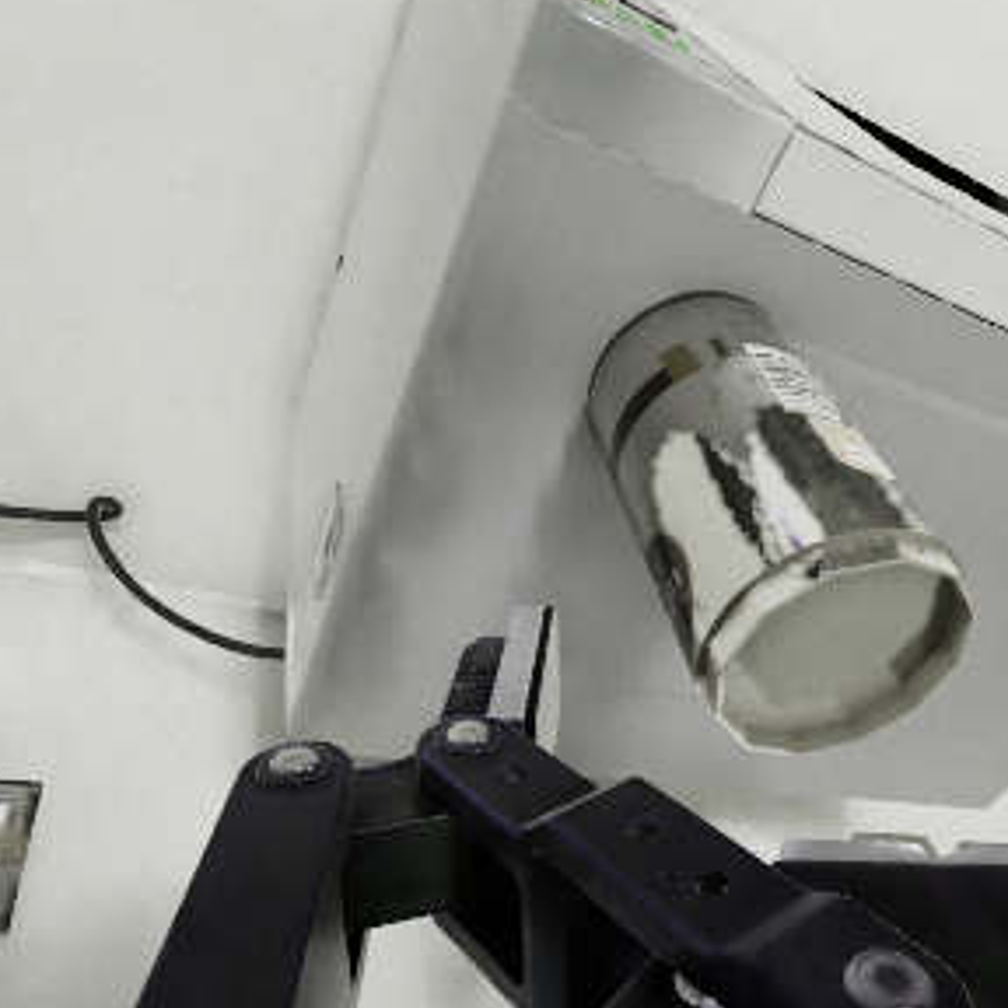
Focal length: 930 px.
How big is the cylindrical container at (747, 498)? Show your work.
Actual span: about 14.5 cm
Edges: (608, 343), (900, 720)
Apparent span = sqrt((900 - 608)^2 + (720 - 343)^2) = 477 px
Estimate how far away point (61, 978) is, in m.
0.405
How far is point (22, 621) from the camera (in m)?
0.535
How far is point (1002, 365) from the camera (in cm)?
34.7
